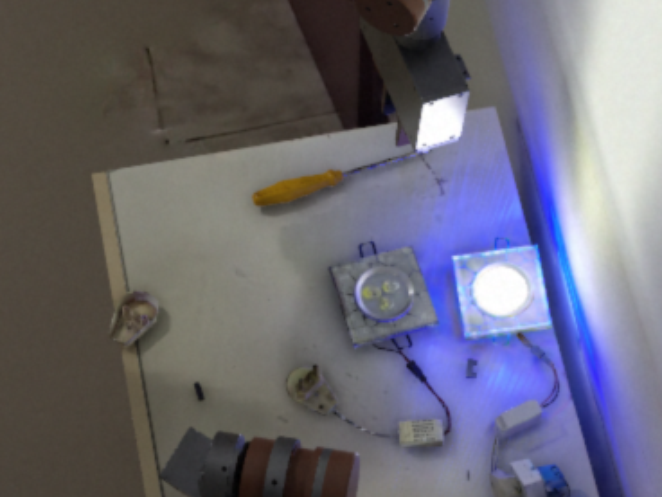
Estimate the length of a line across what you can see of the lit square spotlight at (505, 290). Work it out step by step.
Real size ≈ 8.1 cm
Opposite edges: (458, 299), (544, 283)
Apparent size = √((544 − 458)² + (299 − 283)²) = 87 px
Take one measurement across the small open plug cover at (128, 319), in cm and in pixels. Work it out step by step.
Real size ≈ 5.5 cm
Opposite edges: (110, 338), (152, 296)
Apparent size = √((152 − 110)² + (338 − 296)²) = 59 px
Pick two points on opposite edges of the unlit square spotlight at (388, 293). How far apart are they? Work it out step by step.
Real size ≈ 8.1 cm
Opposite edges: (341, 309), (424, 282)
Apparent size = √((424 − 341)² + (309 − 282)²) = 87 px
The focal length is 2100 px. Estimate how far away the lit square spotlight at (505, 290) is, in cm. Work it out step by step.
Distance from the camera = focal length × real size ÷ apparent size = 2100 × 8.1 ÷ 87 = 195.5 cm
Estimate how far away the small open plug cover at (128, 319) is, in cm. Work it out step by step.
Distance from the camera = focal length × real size ÷ apparent size = 2100 × 5.5 ÷ 59 = 195.8 cm
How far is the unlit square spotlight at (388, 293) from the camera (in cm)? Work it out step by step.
Distance from the camera = focal length × real size ÷ apparent size = 2100 × 8.1 ÷ 87 = 195.5 cm
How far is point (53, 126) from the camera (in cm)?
286.9
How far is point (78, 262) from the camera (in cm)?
277.7
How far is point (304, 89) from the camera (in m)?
2.914
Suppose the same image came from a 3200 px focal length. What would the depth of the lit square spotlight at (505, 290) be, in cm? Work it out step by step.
Distance from the camera = focal length × real size ÷ apparent size = 3200 × 8.1 ÷ 87 = 297.9 cm
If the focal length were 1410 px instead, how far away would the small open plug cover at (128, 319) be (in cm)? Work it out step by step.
Distance from the camera = focal length × real size ÷ apparent size = 1410 × 5.5 ÷ 59 = 131.4 cm
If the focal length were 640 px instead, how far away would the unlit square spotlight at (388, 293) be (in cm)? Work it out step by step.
Distance from the camera = focal length × real size ÷ apparent size = 640 × 8.1 ÷ 87 = 59.6 cm
